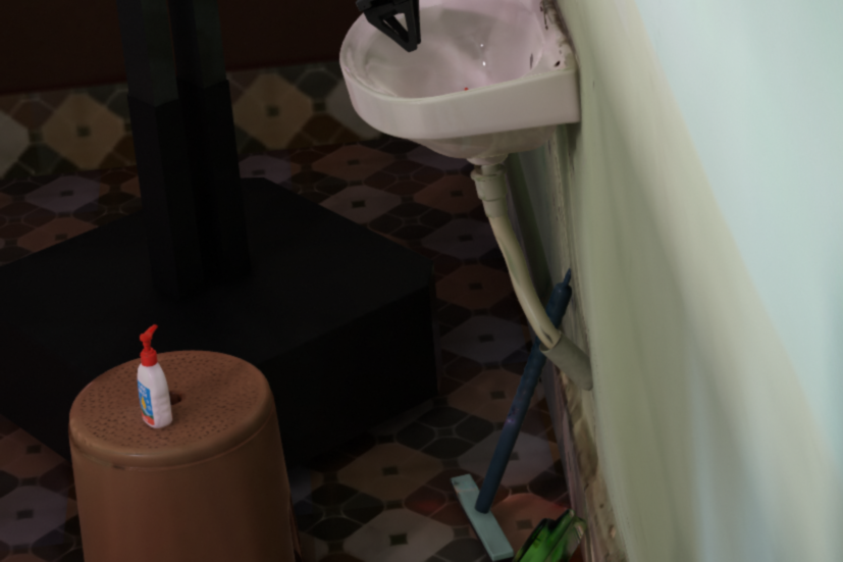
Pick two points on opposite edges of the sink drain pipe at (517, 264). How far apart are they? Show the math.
Physical size ≈ 26.9 cm
Edge pixels: (486, 165), (543, 343)
Apparent size = sqrt((543 - 486)^2 + (343 - 165)^2) = 187 px
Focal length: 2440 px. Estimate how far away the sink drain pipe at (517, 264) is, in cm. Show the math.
Distance from the camera = focal length * physical size / apparent size = 2440 * 26.9 / 187 = 351.0 cm
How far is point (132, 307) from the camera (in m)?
4.00
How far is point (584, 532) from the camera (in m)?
3.54
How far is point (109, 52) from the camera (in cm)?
499.1
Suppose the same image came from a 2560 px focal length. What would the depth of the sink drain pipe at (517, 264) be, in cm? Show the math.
Distance from the camera = focal length * physical size / apparent size = 2560 * 26.9 / 187 = 368.3 cm
